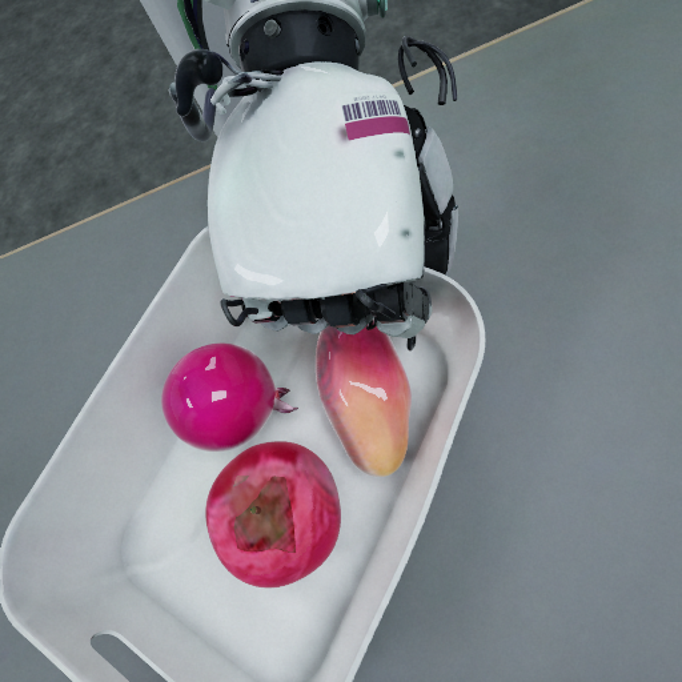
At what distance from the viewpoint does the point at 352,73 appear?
159 mm

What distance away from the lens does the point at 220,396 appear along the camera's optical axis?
10.62 inches

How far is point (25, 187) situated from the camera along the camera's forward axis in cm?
166.2

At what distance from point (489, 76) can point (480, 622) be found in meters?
0.472

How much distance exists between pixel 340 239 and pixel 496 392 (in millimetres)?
207

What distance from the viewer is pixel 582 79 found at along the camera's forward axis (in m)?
0.399

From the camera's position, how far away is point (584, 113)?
0.385 m

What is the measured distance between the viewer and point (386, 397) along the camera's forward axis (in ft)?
0.888

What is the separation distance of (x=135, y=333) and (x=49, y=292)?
221 millimetres

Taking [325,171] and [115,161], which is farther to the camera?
[115,161]

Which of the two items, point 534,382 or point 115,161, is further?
point 115,161

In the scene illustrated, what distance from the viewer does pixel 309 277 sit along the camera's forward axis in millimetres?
169

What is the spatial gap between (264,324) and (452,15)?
1871 millimetres

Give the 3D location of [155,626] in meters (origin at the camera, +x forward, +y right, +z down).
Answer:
(0.274, -0.121, 0.186)

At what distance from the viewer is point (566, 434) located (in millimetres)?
296

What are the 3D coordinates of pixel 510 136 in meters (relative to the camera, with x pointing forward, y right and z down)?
(0.391, 0.158, -0.190)
